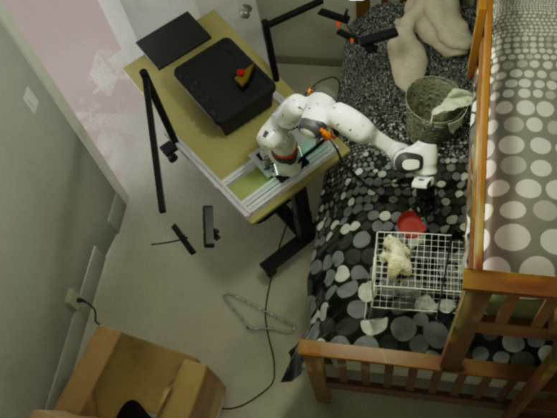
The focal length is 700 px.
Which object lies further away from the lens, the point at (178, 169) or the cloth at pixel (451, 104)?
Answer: the point at (178, 169)
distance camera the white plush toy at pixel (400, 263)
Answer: 263 centimeters
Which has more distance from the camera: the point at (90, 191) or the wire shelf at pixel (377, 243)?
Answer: the point at (90, 191)
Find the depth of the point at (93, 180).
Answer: 389 centimeters
